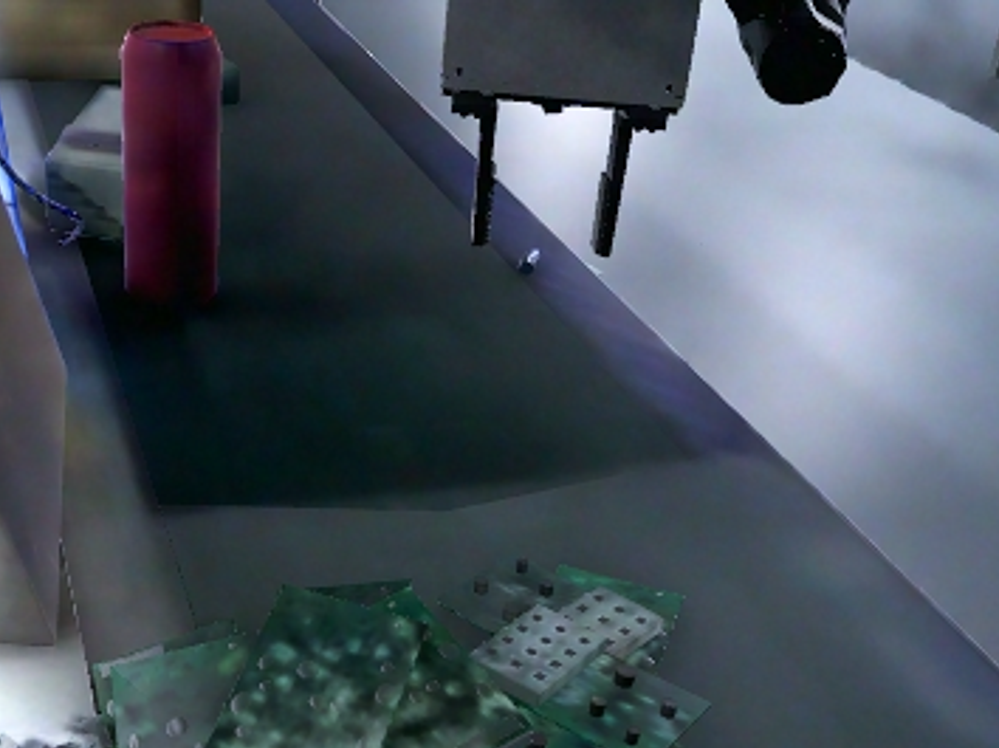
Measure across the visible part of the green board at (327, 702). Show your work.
Real span ≈ 5.7 cm
Opposite edges: (243, 668), (389, 727)
Apparent span = √((389 - 243)² + (727 - 668)²) = 157 px
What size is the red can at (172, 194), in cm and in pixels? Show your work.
Real span ≈ 16.5 cm
Opposite edges: (172, 20), (172, 310)
Apparent span = 310 - 20 = 290 px
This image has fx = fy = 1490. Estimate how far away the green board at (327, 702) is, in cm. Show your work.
Depth = focal length · real span / apparent span = 1490 · 5.7 / 157 = 54.1 cm
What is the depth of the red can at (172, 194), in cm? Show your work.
Depth = focal length · real span / apparent span = 1490 · 16.5 / 290 = 84.8 cm
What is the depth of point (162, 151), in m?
0.846
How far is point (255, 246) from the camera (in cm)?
100.1
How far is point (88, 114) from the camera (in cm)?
104.7
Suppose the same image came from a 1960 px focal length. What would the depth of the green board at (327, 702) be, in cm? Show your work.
Depth = focal length · real span / apparent span = 1960 · 5.7 / 157 = 71.2 cm
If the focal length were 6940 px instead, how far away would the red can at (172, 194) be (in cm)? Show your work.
Depth = focal length · real span / apparent span = 6940 · 16.5 / 290 = 394.9 cm
